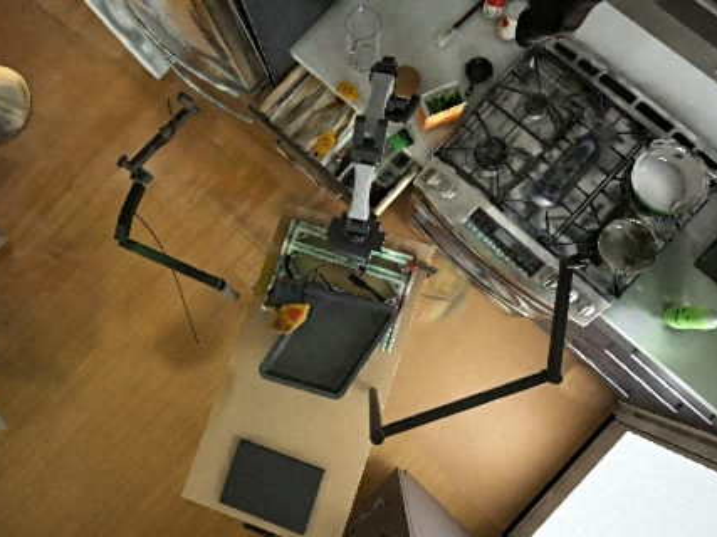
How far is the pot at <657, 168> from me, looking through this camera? 1.49 metres
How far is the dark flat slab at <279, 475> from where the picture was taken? 1.58 metres
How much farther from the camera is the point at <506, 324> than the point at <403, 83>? 0.83 metres
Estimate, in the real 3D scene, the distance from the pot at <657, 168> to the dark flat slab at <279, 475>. 1.67 metres
